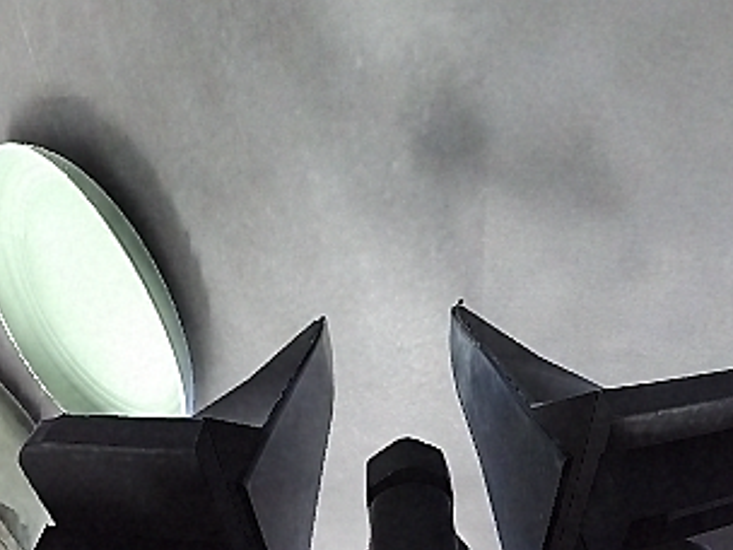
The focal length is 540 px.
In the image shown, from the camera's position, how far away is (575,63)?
0.126 m

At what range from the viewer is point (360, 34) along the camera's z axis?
15.0 cm

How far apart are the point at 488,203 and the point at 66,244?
9.21 inches

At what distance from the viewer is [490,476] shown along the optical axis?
10.3 centimetres

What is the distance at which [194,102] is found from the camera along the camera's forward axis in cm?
18.9

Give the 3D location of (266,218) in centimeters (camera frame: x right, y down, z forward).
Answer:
(-3.7, -2.1, 19.7)

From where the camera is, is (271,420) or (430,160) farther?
(430,160)

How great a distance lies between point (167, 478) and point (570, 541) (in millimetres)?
55

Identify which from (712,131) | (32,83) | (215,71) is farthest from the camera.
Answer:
(32,83)

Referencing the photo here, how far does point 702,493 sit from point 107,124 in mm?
247

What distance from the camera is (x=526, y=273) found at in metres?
0.159

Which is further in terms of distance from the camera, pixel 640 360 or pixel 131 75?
pixel 131 75

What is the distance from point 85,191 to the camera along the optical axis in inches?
8.03

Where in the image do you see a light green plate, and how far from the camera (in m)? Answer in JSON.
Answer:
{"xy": [71, 266], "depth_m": 0.276}

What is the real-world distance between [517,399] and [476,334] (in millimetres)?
30

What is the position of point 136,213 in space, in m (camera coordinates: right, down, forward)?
(-0.107, -0.027, 0.233)

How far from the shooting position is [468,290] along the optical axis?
0.562ft

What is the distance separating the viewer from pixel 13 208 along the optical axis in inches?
11.07
